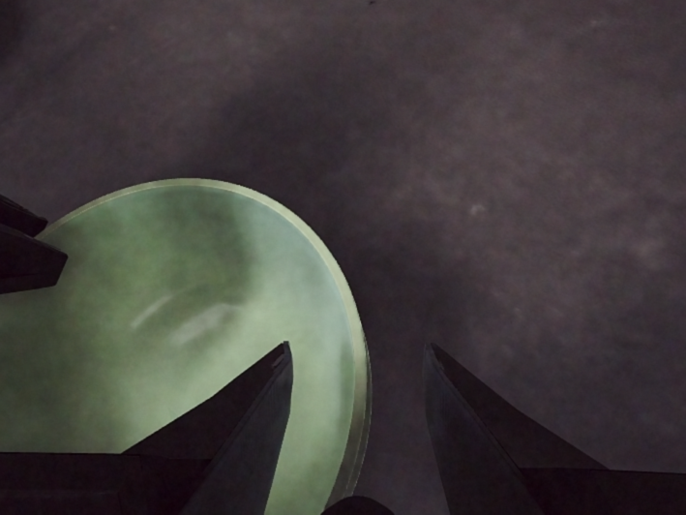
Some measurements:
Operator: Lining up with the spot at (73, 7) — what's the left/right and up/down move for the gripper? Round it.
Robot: 20 centimeters to the left / 12 centimeters up.
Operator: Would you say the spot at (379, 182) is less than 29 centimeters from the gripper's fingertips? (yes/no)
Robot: Yes.
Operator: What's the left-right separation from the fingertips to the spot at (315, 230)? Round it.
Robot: 2 centimeters to the left.
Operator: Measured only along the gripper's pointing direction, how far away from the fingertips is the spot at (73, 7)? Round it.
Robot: 24 centimeters.
